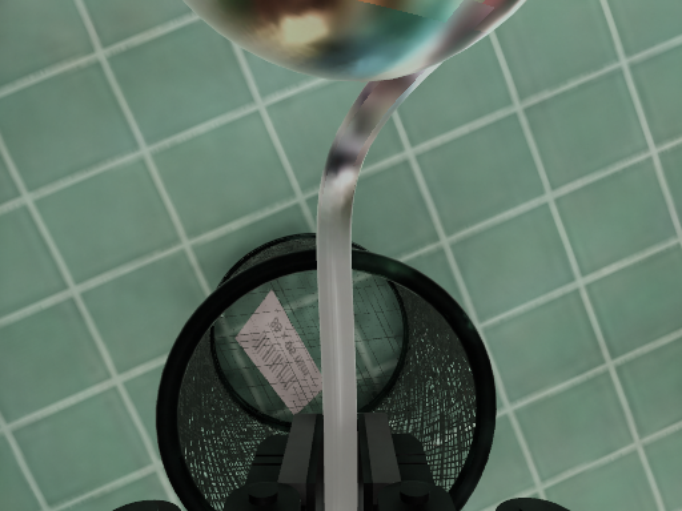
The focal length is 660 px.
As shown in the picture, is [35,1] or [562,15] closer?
[35,1]

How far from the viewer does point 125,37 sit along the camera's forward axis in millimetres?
249

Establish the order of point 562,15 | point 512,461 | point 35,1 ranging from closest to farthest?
point 35,1, point 562,15, point 512,461

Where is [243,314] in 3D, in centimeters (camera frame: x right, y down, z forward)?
(-3.9, 2.4, 26.4)

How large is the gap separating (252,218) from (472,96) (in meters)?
0.100

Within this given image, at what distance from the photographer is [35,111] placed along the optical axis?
249 mm

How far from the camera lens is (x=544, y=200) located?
0.896ft

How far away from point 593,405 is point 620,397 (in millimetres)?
12

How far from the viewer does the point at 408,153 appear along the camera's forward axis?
0.265 m

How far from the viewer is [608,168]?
0.274 meters

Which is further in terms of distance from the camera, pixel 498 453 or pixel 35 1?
pixel 498 453

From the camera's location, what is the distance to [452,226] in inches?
10.65

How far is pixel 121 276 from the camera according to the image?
259 millimetres

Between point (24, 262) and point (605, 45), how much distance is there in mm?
244

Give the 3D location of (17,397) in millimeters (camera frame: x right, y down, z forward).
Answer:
(-127, 56, 260)

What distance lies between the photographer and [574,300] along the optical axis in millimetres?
280

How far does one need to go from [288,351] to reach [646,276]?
154 millimetres

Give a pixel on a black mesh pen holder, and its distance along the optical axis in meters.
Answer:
[297,253], 0.168 meters
